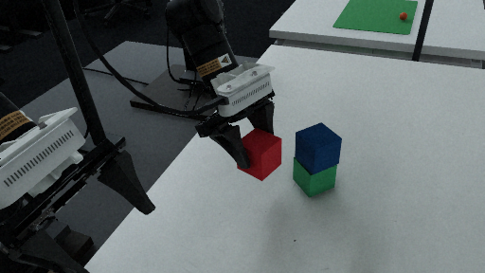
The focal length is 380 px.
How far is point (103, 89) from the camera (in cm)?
102.3
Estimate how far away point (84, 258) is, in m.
0.594
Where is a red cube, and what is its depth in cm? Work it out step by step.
Location: (270, 145)
Edge pixels: (250, 175), (269, 132)
Apparent span = √((269 - 250)² + (175 - 132)²) = 47 px
Real span ≈ 7.0 cm
Distance from the camera = focal length · real span / apparent span = 380 · 7.0 / 47 = 56.6 cm
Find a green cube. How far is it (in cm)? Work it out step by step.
Location: (299, 177)
Edge pixels: (292, 176), (335, 183)
Apparent span = √((335 - 292)² + (183 - 176)²) = 44 px
Real span ≈ 7.0 cm
Distance from the camera = focal length · real span / apparent span = 380 · 7.0 / 44 = 60.5 cm
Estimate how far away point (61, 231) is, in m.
0.571
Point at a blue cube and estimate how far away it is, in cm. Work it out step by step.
Location: (326, 153)
Edge pixels: (294, 157), (341, 138)
Apparent span = √((341 - 294)² + (157 - 138)²) = 51 px
Real span ≈ 8.2 cm
Distance from the camera = focal length · real span / apparent span = 380 · 8.2 / 51 = 61.1 cm
